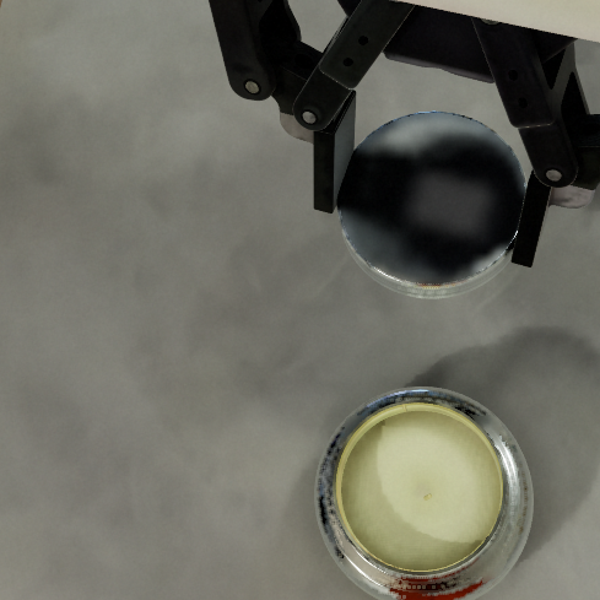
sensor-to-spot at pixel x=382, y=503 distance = 362 millimetres
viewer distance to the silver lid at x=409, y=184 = 334 millimetres
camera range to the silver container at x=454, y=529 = 356 millimetres
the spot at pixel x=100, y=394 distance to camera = 438 millimetres
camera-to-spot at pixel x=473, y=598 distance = 361 millimetres
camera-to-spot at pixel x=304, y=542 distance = 406 millimetres
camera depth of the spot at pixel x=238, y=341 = 435 millimetres
